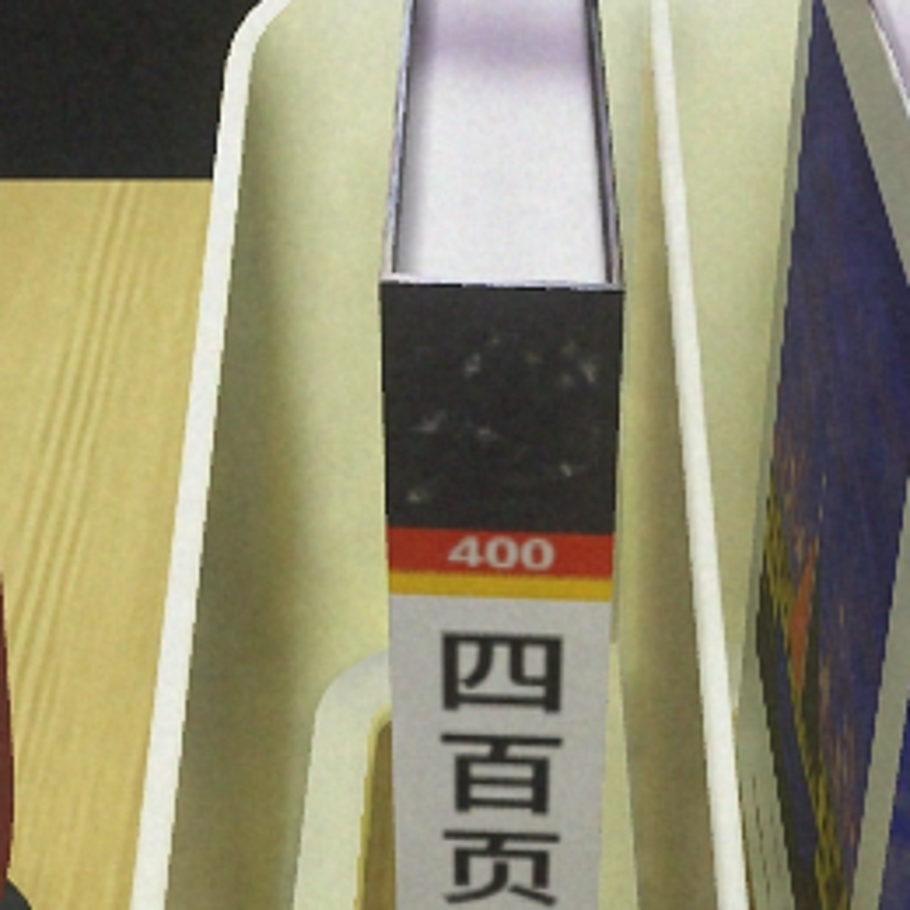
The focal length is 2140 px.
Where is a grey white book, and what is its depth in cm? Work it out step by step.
Location: (533, 176)
Opposite edges: (382, 374), (622, 374)
Size in pixels = 622 - 382 = 240 px
Actual size ~ 3.2 cm
Distance from the camera = focal length * actual size / size in pixels = 2140 * 3.2 / 240 = 28.5 cm
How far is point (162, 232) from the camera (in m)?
0.748
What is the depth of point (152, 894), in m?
0.317
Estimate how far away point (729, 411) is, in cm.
52.3
